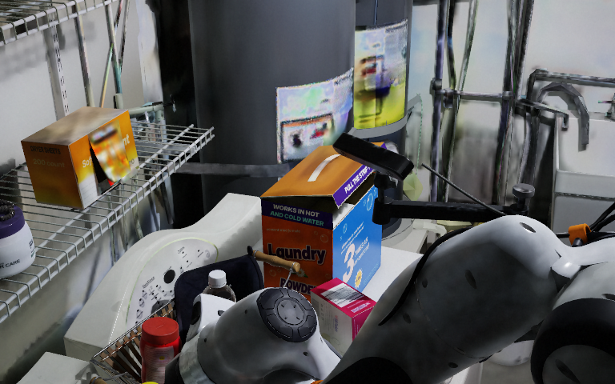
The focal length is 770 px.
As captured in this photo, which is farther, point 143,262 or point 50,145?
point 143,262

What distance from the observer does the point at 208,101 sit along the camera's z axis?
206.0 centimetres

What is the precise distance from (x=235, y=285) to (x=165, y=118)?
0.874m

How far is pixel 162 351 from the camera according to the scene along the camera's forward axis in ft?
4.346

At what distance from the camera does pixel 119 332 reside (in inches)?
56.23

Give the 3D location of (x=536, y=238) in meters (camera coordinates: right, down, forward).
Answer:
(0.188, 0.039, 0.635)

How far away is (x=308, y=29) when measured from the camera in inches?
75.67

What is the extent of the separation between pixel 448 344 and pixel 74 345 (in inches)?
37.24

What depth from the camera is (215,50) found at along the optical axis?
197.1 centimetres

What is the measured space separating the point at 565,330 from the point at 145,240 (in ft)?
3.833

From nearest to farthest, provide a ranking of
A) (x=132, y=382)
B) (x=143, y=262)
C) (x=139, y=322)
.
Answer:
(x=132, y=382), (x=139, y=322), (x=143, y=262)

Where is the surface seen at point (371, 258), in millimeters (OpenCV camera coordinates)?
(141, 146, 1703)

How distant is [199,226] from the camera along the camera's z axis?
1814mm

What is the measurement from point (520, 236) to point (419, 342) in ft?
0.436

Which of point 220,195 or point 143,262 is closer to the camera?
point 143,262

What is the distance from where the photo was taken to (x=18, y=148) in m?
1.621

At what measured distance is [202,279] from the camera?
150.3 cm
